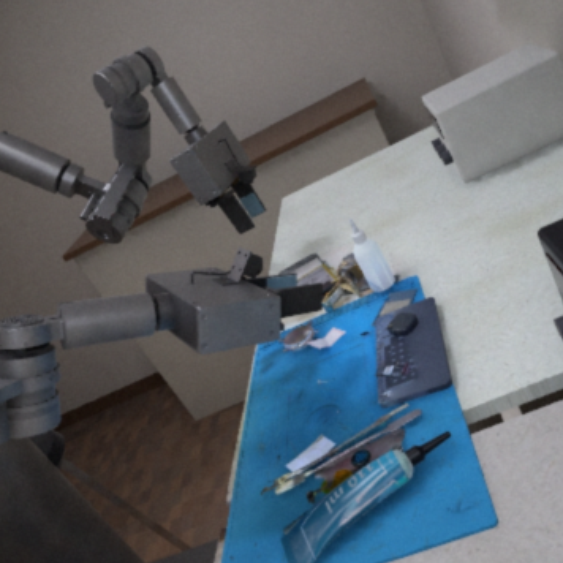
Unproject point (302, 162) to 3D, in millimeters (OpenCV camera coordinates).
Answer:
(73, -406, 2016)

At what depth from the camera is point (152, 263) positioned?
7.300 ft

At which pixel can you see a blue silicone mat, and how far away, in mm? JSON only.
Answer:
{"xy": [438, 483], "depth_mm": 492}

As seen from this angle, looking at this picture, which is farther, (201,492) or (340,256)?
(201,492)

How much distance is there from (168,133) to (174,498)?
1.391m

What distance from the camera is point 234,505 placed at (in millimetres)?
597

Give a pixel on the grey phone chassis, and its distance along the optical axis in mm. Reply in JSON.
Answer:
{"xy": [424, 364], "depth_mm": 614}

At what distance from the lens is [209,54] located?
2270 mm

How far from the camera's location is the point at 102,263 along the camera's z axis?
2235 millimetres

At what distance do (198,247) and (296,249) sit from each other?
3.787ft

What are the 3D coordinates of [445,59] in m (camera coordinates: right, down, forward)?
(0.618, -0.840, 2.199)

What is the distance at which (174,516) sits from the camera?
2119 mm

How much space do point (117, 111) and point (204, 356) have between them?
5.162 feet

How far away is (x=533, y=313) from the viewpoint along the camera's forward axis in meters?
0.607

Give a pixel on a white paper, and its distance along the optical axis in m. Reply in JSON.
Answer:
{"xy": [323, 446], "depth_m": 0.597}

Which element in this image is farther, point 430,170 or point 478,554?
point 430,170

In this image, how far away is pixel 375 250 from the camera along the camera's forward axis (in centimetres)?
76.5

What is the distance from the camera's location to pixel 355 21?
2183 mm

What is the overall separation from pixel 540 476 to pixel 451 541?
0.274 feet
